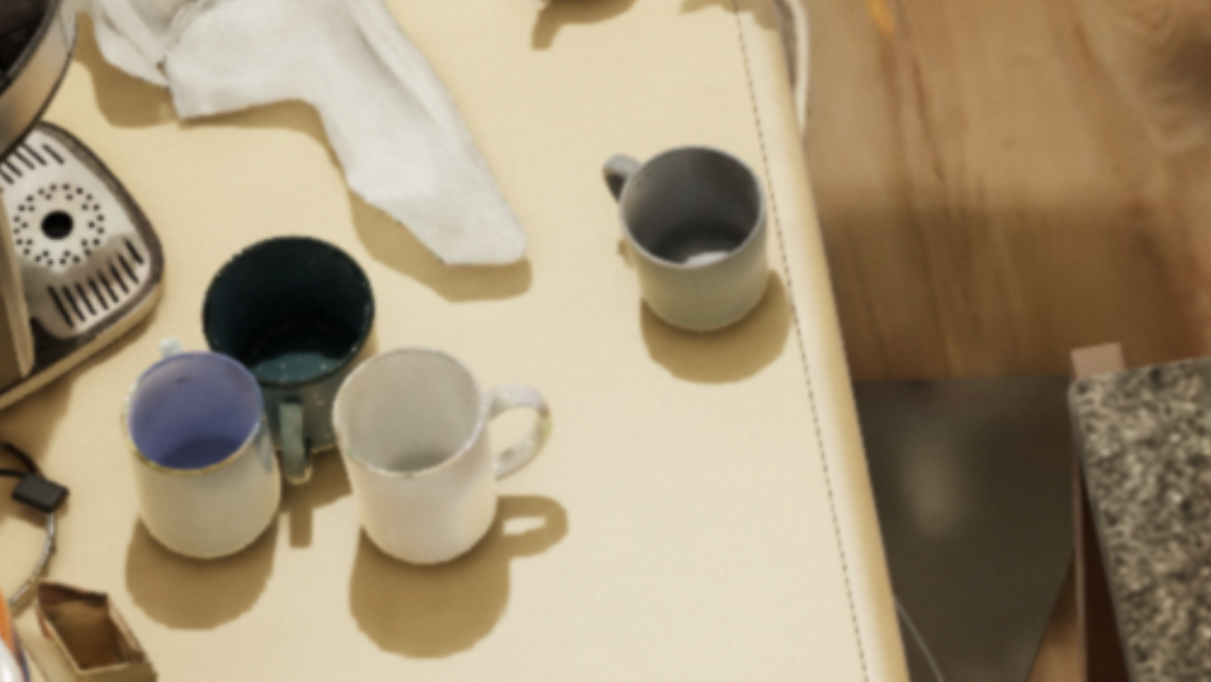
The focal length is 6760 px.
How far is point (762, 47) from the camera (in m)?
4.297
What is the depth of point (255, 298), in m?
4.156
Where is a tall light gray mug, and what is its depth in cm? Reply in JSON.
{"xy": [404, 492], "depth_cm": 400.7}
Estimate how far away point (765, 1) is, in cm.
432.0
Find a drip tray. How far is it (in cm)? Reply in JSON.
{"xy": [47, 279], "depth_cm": 420.2}
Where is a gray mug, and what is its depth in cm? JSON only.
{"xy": [692, 245], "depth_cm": 420.9}
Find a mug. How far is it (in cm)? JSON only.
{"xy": [180, 436], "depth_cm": 413.2}
